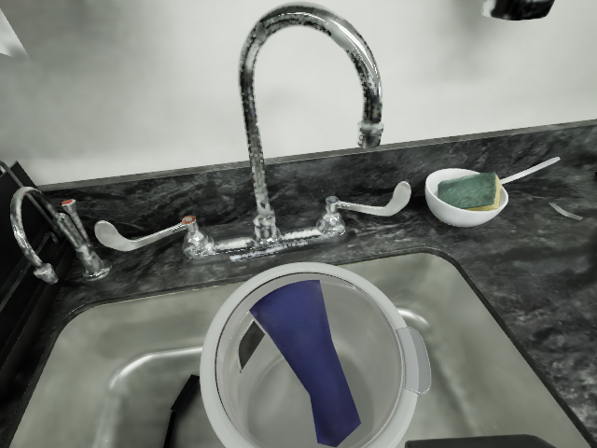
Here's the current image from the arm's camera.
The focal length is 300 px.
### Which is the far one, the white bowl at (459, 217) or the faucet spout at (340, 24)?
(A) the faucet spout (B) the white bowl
B

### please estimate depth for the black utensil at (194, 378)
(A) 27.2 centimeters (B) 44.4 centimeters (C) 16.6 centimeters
B

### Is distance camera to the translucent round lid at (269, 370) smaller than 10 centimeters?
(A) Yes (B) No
B

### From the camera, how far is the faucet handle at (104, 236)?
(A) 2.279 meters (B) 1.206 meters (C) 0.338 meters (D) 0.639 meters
C

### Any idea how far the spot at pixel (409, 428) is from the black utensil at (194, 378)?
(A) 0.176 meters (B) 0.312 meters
B

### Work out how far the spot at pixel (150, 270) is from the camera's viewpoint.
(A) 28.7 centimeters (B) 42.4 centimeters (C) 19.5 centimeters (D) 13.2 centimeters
B

